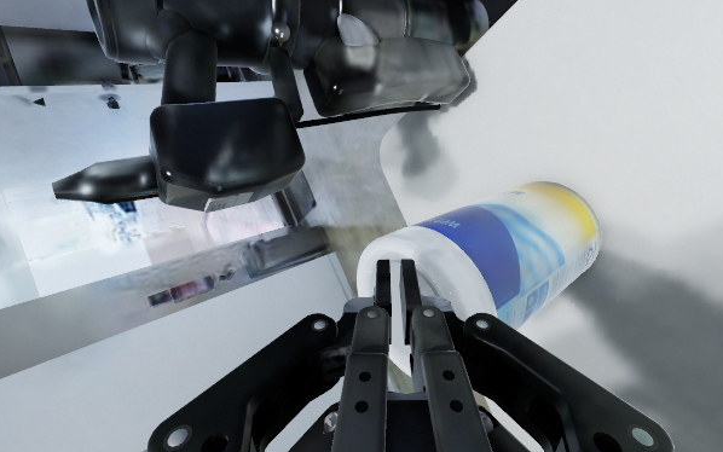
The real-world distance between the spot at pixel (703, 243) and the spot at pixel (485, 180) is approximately 0.20m.
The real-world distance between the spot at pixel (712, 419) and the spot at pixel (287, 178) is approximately 0.41m.
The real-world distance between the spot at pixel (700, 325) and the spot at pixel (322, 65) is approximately 0.38m.
